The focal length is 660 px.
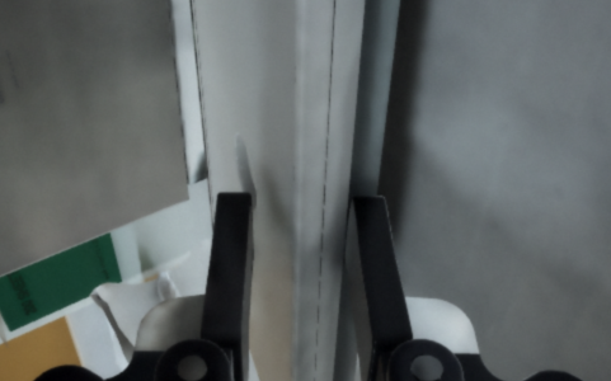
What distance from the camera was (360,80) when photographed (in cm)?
12.9

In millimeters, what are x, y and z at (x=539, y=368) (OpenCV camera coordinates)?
(55, 42, 158)

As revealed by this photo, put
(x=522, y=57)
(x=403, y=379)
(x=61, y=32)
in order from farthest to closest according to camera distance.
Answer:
(x=61, y=32) → (x=522, y=57) → (x=403, y=379)

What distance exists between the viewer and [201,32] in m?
0.19

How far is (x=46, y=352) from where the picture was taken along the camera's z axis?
2.884 ft

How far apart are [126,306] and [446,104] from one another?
1.171 feet

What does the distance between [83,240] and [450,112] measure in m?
0.18

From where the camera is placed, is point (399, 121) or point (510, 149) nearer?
point (510, 149)

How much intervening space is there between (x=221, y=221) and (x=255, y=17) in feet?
0.13

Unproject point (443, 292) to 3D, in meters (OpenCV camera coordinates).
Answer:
(0.037, 0.027, 0.180)

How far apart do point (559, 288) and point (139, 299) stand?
0.37m

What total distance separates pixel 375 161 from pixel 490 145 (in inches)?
0.98

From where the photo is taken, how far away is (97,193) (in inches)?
10.24

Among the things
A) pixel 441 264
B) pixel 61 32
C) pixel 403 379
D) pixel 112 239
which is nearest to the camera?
pixel 403 379

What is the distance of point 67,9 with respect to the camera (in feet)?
0.67

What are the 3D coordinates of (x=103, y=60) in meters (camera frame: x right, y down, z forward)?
(-0.070, -0.045, 0.224)

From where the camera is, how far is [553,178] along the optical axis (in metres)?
0.13

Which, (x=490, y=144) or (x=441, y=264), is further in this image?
(x=441, y=264)

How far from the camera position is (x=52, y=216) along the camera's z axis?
0.834 ft

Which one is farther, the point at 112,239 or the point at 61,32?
the point at 112,239

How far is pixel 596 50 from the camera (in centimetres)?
11.4

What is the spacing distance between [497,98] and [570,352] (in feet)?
0.19

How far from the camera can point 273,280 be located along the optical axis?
0.17m
